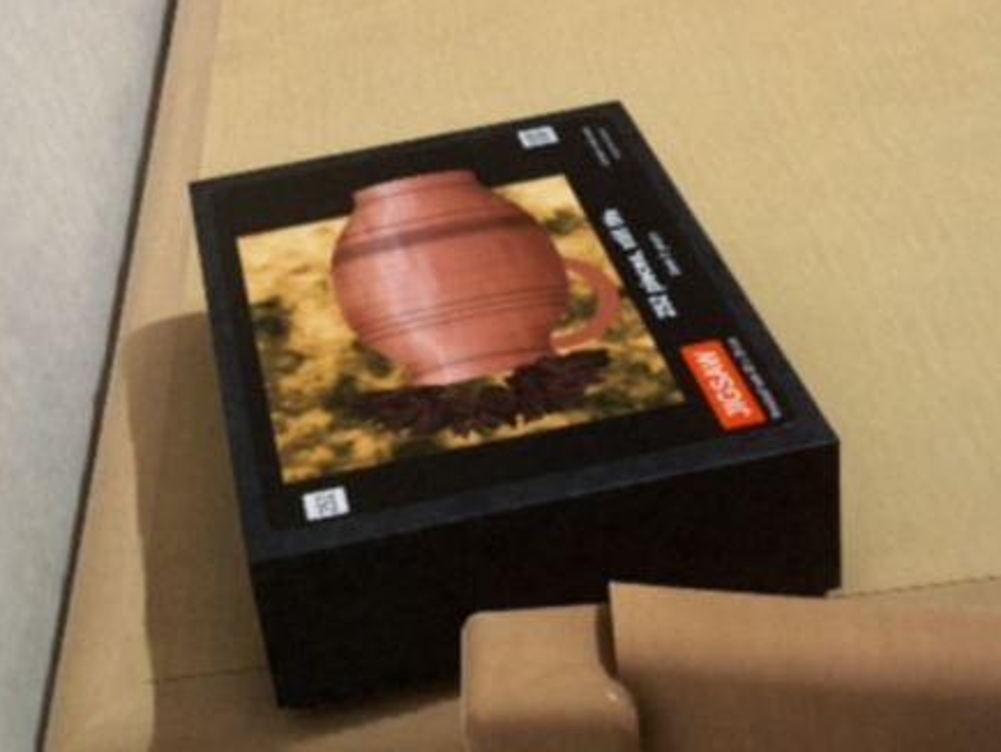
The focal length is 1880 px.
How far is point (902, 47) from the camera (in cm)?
74.2
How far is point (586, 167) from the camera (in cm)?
58.3
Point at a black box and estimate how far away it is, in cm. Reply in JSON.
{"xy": [446, 358], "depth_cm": 50.2}
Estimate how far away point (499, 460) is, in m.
0.461
